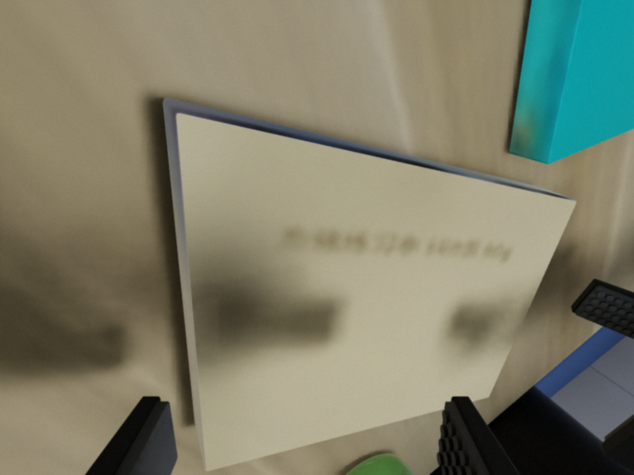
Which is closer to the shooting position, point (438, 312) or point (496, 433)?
point (438, 312)

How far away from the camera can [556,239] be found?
183mm

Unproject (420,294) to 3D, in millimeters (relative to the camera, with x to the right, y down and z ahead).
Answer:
(43, 24, 151)

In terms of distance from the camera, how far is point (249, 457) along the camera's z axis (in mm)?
148

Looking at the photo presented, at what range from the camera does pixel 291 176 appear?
0.101 m

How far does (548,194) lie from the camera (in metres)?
0.162

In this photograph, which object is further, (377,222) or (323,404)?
(323,404)

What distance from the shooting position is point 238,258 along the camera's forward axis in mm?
104

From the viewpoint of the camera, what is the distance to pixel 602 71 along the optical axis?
146mm

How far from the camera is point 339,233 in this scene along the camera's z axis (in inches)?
4.61

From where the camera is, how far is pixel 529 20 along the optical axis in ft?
0.467

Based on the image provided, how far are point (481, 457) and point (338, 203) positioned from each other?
0.074 meters

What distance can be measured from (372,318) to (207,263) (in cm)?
7.3

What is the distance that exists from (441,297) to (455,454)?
3.12 inches

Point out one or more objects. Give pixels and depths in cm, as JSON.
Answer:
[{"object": "beige booklet", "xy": [358, 326], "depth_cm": 14.2}]

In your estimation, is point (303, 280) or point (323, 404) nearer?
point (303, 280)

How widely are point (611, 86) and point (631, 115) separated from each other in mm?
30

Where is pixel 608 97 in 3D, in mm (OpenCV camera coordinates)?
(126, -61, 155)
